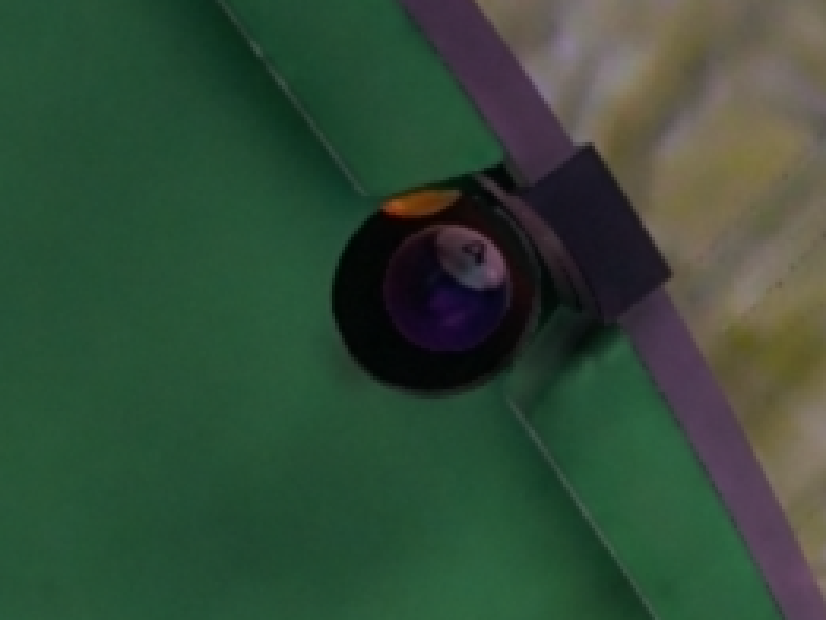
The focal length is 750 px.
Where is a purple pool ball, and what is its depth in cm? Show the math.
Position in the image: (466, 302)
Opposite edges: (383, 287), (509, 287)
Span in the image = 509 − 383 = 126 px
Actual span ≈ 2.4 cm
Distance from the camera = focal length × actual span / span in the image = 750 × 2.4 / 126 = 14.3 cm
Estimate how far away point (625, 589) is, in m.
0.13
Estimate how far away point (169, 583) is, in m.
0.12
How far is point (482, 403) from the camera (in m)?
0.12
